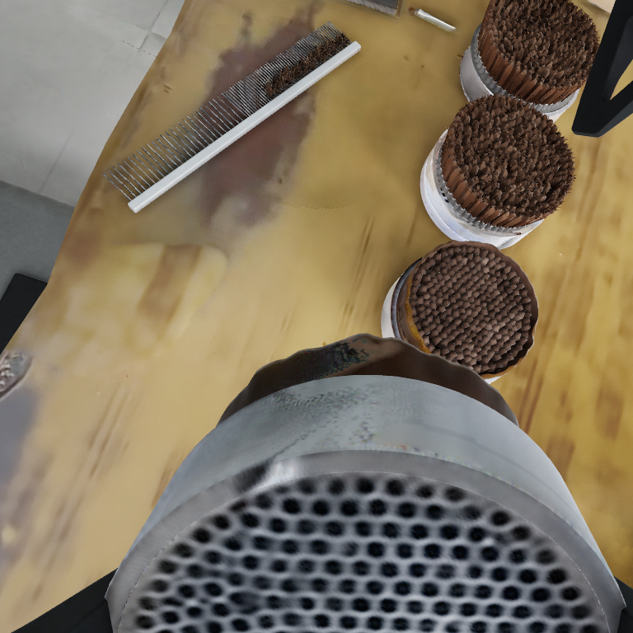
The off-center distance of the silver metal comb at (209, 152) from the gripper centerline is 9.7 centimeters left.
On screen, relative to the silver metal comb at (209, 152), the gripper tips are lower.
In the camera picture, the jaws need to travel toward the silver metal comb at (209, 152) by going up.
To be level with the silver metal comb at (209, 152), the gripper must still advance 25.8 centimeters.
